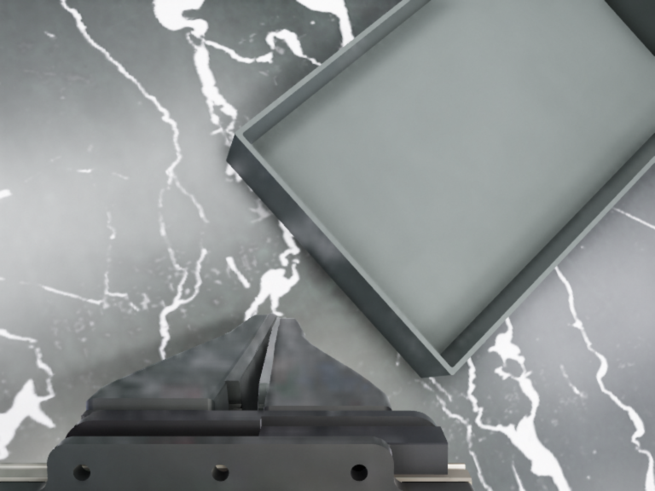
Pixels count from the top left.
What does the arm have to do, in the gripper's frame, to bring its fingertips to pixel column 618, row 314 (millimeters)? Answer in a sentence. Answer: Relative to the gripper's fingertips, pixel column 618, row 314 is positioned 119 millimeters to the right, 4 millimeters up and 63 millimeters forward.
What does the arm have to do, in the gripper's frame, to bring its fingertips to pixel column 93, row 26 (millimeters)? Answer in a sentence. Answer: Relative to the gripper's fingertips, pixel column 93, row 26 is positioned 61 millimeters to the left, 102 millimeters up and 49 millimeters forward.
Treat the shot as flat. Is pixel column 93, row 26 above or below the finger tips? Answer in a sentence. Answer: Pixel column 93, row 26 appears above the finger tips in the shot.
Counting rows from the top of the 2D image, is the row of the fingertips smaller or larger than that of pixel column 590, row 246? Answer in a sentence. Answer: The row number is larger for the fingertips.
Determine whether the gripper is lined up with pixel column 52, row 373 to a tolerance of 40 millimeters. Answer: Nope
